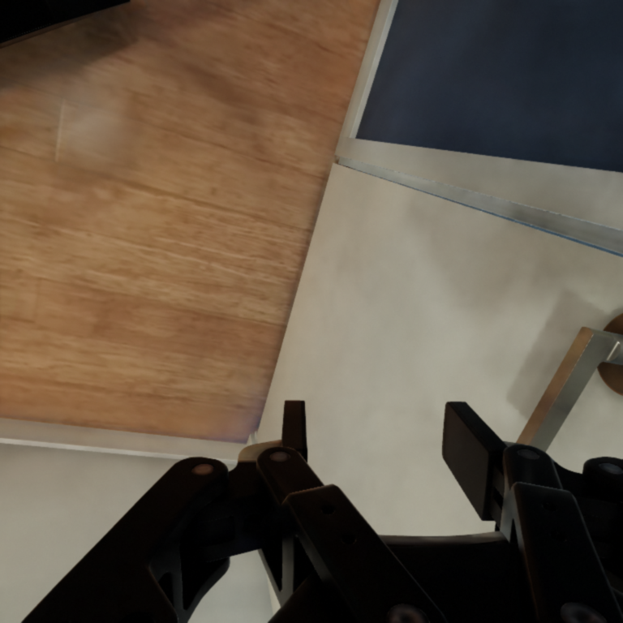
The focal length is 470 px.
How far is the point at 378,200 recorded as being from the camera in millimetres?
846

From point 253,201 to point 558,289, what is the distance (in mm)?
858

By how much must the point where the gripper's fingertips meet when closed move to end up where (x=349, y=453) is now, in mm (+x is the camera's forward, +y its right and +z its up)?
(616, 41, -199)

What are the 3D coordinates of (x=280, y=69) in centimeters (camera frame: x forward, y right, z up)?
(106.2, -7.1, 55.2)

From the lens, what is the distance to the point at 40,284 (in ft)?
3.660

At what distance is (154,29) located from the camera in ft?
3.208

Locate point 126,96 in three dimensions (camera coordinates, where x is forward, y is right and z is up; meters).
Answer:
(1.011, -0.403, 0.468)

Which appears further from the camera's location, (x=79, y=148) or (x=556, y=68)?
(x=79, y=148)

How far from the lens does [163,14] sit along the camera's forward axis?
971 millimetres

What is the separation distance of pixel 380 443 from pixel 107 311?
81.2cm

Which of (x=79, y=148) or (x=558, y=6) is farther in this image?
(x=79, y=148)

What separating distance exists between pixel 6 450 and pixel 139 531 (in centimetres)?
130.5

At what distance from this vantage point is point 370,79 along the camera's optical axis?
1.039 meters

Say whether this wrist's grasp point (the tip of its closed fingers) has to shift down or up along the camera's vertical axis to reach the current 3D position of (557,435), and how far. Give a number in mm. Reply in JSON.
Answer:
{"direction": "down", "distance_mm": 67}

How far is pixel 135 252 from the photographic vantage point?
114.0 cm

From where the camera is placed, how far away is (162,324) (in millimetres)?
1225

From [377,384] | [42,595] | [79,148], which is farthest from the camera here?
[79,148]

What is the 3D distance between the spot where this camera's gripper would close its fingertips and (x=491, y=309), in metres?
0.387

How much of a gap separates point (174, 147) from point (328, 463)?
2.540 ft

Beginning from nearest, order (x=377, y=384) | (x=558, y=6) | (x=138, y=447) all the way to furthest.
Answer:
(x=558, y=6)
(x=377, y=384)
(x=138, y=447)

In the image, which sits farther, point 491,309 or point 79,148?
point 79,148

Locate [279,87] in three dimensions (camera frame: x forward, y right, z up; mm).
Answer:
(1075, -74, 518)

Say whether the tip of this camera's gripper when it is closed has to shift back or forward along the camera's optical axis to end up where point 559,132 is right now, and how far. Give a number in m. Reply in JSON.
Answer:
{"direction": "forward", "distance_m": 0.324}

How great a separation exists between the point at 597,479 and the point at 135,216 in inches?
44.91

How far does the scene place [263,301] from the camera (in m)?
1.267

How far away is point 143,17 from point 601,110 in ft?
2.997

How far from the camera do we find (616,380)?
0.350 metres
